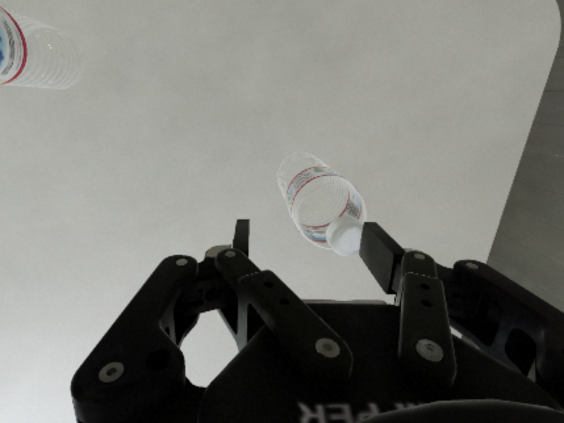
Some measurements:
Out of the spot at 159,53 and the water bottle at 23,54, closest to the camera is the water bottle at 23,54.
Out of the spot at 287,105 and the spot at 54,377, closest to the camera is the spot at 287,105.
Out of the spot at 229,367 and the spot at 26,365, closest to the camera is the spot at 229,367.
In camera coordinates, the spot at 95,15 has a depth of 29 cm.
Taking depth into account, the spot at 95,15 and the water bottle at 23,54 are 12 cm apart.
